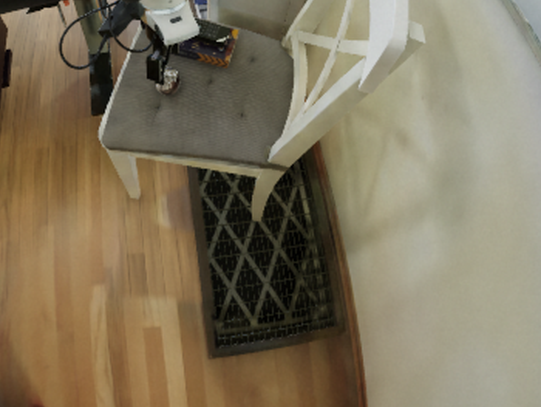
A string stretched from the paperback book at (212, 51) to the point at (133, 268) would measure 71.6 cm.
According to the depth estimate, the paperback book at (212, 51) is 81.5 cm from the camera.
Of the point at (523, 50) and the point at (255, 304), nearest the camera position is the point at (523, 50).
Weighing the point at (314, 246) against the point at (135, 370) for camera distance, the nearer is the point at (135, 370).
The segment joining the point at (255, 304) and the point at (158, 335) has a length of 32.4 cm.
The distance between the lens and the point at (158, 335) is 108.3 cm.
